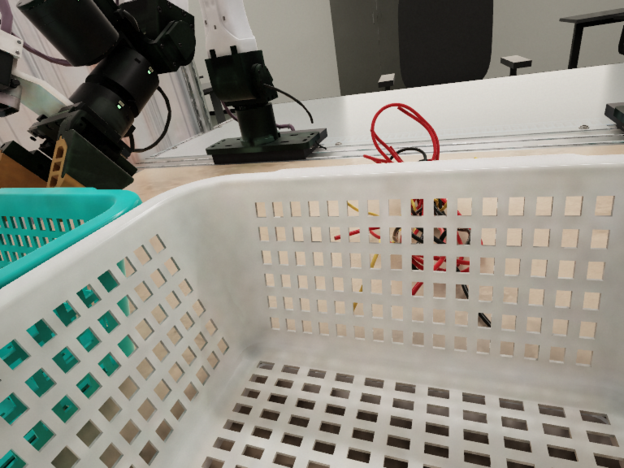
Prompt: What is the distance between the camera and the white plastic basket at (x=216, y=258)?
1) 209 millimeters
2) 764 millimeters
3) 399 millimeters
Response: 1

Prompt: Does the spot at (x=10, y=67) appear closer to the camera than the spot at (x=63, y=419) in this picture?
1) No
2) Yes
Response: 1

Prompt: Which of the spot at (x=391, y=182) or the spot at (x=562, y=301) is the shorter distance from the camera?
1) the spot at (x=391, y=182)
2) the spot at (x=562, y=301)
Response: 1

